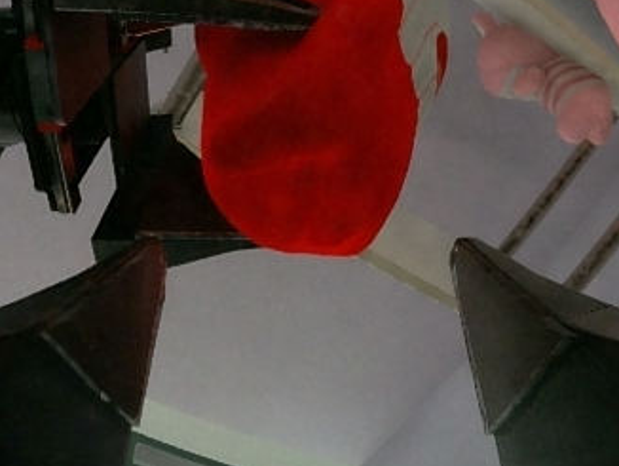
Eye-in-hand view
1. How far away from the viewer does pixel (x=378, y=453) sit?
43.8 inches from the camera.
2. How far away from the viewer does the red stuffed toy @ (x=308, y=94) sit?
3.2 inches from the camera.
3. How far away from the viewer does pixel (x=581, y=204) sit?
34.3 inches from the camera.
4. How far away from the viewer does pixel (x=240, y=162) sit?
3.2 inches from the camera.
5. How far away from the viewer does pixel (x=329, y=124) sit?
3.4 inches from the camera.
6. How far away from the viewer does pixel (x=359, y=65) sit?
3.5 inches from the camera.
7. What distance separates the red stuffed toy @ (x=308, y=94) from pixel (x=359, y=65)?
Straight line: 0.5 inches.
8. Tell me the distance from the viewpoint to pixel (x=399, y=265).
About 21.4 inches.
